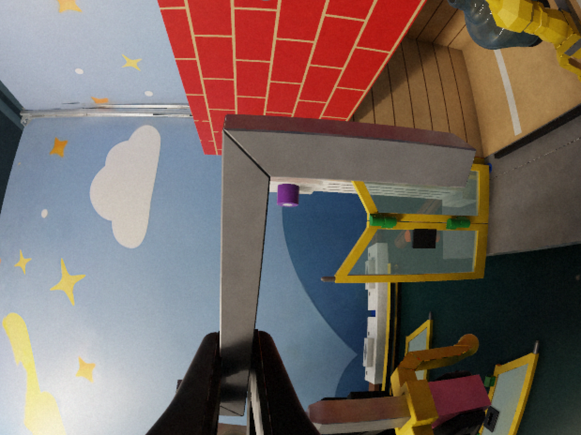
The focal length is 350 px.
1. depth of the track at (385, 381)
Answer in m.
0.556m
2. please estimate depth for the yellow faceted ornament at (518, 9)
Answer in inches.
5.3in
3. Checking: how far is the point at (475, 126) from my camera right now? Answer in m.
0.345m
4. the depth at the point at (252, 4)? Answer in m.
0.141m
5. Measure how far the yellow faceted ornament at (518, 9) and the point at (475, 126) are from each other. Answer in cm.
22.7cm
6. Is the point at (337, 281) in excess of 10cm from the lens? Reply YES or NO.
YES
